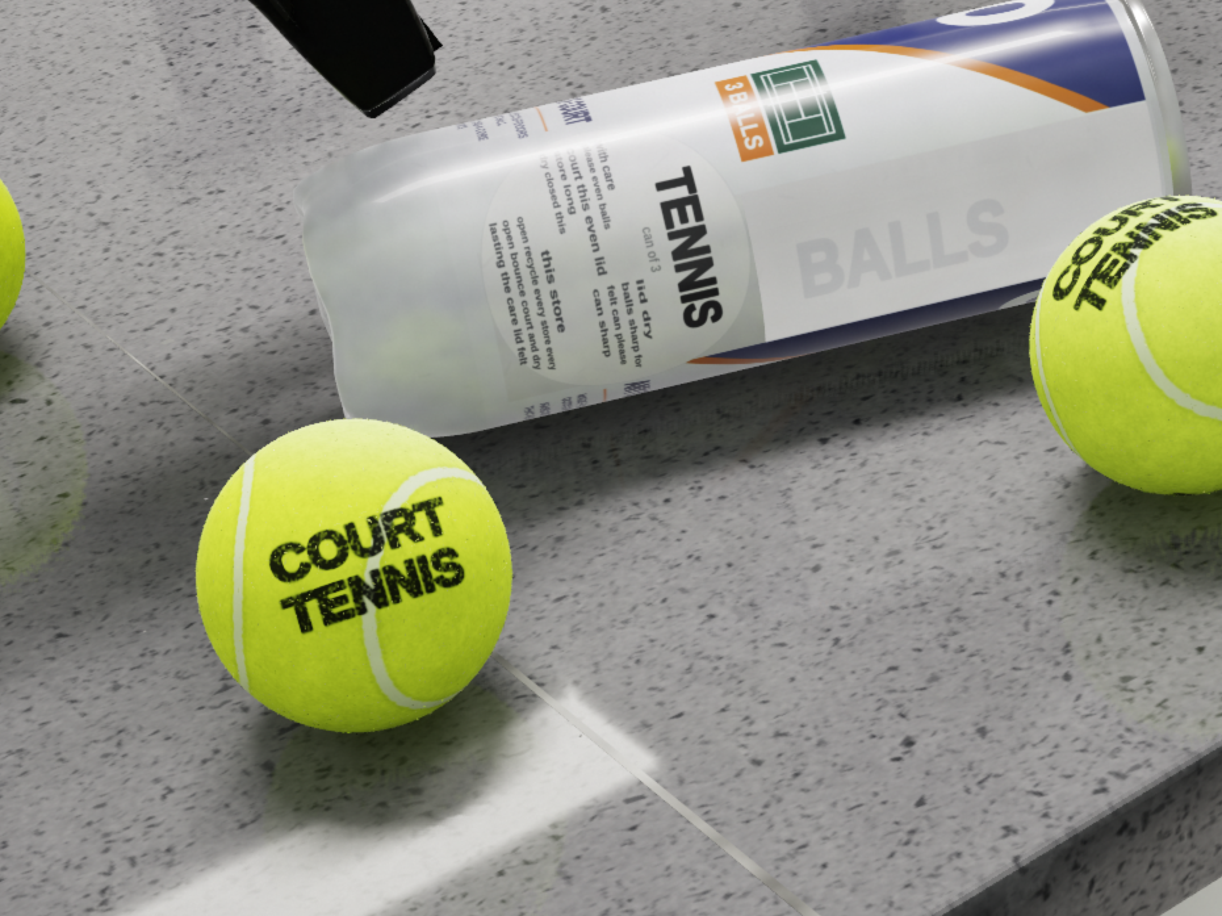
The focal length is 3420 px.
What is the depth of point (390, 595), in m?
0.703
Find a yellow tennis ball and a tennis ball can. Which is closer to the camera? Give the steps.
Yellow tennis ball: pixel (340, 535), depth ≈ 70.2 cm
Tennis ball can: pixel (577, 250), depth ≈ 80.5 cm
Comparison: 70.2 < 80.5
Closer to the camera: yellow tennis ball
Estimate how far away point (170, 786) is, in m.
0.735
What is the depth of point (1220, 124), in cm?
93.7
